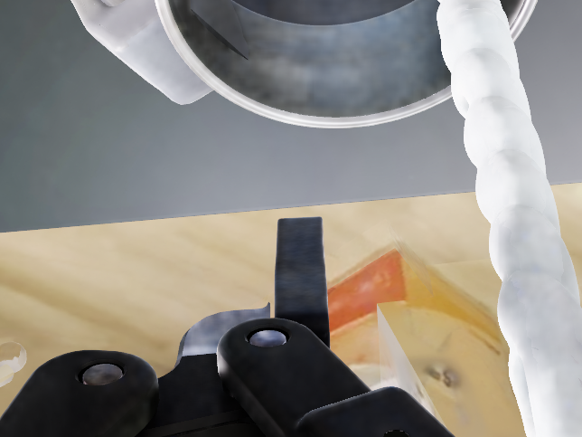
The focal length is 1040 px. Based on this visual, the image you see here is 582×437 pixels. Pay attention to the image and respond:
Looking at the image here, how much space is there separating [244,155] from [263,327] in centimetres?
44.9

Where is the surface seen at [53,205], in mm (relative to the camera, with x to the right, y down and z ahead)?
(-132, -7, 590)

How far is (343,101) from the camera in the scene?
251mm

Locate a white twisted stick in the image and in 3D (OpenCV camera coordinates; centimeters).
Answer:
[537,284], at (3.6, 1.0, 15.0)

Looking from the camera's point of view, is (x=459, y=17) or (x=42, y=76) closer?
(x=459, y=17)

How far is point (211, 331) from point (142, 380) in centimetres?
2.2

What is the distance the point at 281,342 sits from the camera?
4.76 inches

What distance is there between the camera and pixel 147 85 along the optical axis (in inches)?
20.94

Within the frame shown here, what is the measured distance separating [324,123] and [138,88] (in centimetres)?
30.1

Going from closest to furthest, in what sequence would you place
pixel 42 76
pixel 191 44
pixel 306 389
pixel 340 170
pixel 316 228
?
pixel 306 389 < pixel 316 228 < pixel 191 44 < pixel 42 76 < pixel 340 170

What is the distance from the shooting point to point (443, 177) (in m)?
0.594

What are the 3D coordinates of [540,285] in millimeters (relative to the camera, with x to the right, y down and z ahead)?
(36, 10, 150)

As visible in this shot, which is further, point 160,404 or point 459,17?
point 459,17

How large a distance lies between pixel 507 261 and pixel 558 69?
404 mm

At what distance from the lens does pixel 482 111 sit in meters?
0.179

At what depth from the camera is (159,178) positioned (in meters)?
0.580

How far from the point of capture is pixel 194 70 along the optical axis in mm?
233

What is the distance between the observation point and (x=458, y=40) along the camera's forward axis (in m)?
0.196
